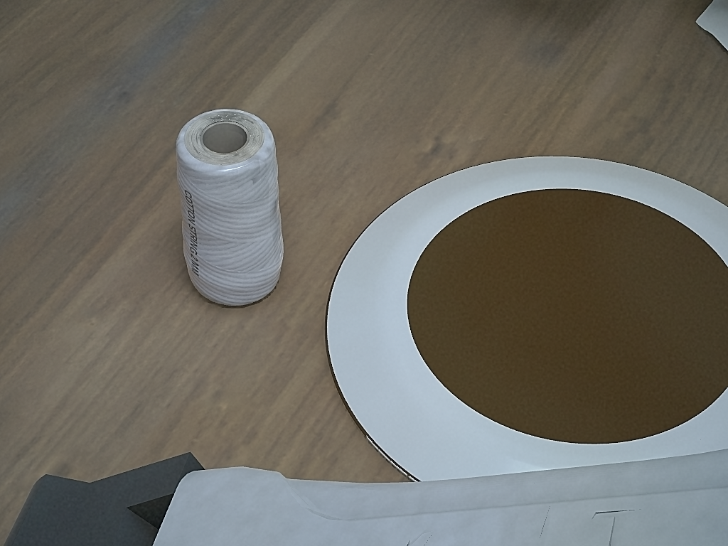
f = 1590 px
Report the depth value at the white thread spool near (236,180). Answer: 77 cm
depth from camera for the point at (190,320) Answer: 84 cm
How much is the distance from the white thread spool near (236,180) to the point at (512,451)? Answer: 19 cm
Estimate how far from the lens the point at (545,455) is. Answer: 76 cm
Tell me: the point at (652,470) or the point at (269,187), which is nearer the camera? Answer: the point at (652,470)
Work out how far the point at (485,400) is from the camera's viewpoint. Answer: 78 cm
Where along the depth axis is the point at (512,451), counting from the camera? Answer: 76 cm
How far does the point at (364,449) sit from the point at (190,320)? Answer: 12 cm
